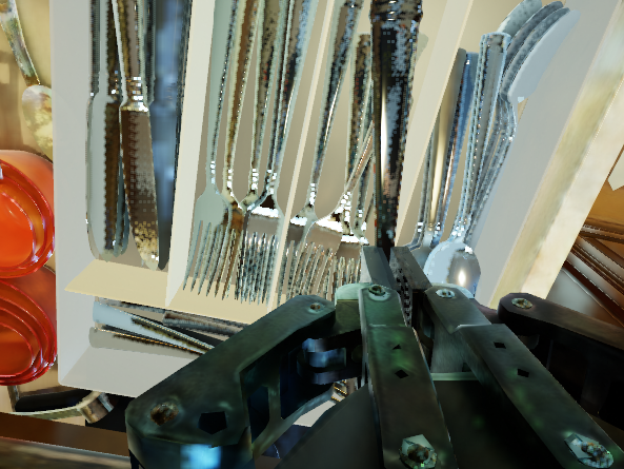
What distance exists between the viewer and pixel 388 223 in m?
0.159

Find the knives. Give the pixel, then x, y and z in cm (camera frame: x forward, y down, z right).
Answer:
(145,229), at (30.5, -0.4, -11.5)

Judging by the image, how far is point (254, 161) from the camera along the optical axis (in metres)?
0.293

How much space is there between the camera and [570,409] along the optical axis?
0.077 metres

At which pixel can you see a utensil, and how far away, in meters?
(535, 56), 0.264 meters

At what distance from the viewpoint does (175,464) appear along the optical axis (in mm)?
77

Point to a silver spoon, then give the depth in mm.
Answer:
(461, 272), 311 mm

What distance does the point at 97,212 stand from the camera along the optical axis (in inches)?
11.98

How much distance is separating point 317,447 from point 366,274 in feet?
0.252

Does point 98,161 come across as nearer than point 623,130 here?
No

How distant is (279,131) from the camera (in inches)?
11.08

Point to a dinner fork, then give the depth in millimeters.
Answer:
[246,13], 262 millimeters

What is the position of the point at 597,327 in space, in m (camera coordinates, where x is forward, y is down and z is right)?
(0.107, 0.022, 0.068)

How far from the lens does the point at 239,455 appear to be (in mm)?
77

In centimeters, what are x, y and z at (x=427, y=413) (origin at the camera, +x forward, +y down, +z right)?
(7.6, 3.0, 2.0)

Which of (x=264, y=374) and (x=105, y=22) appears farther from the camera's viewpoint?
(x=105, y=22)

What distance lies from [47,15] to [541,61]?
1.008 ft

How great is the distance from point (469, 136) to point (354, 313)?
7.48 inches

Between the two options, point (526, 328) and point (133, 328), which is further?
point (133, 328)

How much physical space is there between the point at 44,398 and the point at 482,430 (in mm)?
415

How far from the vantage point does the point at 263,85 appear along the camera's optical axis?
27.7 cm
